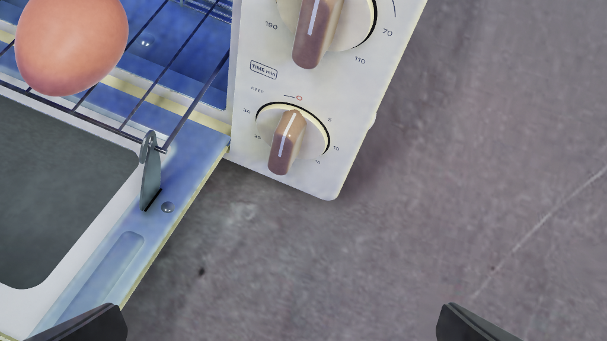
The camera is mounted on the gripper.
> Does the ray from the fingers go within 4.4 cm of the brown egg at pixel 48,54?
no
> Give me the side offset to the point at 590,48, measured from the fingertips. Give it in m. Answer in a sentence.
The lateral move that lines the hand up with the point at 590,48 is 0.251 m right.
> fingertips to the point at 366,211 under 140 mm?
no
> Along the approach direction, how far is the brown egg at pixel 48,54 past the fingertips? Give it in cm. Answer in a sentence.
The brown egg at pixel 48,54 lies ahead of the gripper tips, along the gripper axis, by 11.7 cm.
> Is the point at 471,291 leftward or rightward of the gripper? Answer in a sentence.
To line up with the point at 471,291, the gripper must shift right.
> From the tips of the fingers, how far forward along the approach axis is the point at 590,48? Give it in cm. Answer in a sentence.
In the gripper's forward direction, the gap from the tips to the point at 590,48 measures 33.3 cm.
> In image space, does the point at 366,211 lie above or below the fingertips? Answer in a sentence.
The point at 366,211 appears above the fingertips in the image.
